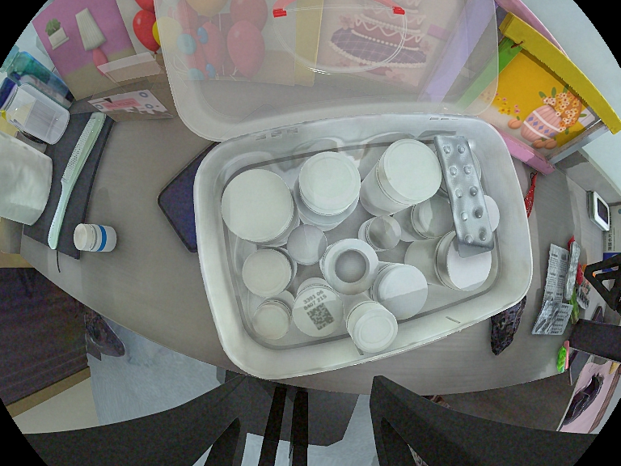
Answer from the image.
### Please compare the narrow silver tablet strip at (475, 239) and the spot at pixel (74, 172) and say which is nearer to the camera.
the narrow silver tablet strip at (475, 239)

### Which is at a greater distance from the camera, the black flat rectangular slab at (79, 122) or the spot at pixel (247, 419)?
the black flat rectangular slab at (79, 122)

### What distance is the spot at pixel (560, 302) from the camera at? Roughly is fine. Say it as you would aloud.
twenty centimetres

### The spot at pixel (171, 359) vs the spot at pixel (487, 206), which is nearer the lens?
the spot at pixel (487, 206)

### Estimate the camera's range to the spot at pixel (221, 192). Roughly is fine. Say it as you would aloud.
sixteen centimetres

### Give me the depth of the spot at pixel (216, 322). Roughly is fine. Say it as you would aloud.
twelve centimetres

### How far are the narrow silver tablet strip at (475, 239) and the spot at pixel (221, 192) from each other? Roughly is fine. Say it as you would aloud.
seventeen centimetres

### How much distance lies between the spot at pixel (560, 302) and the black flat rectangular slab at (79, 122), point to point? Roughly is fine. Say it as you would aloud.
seventy-five centimetres

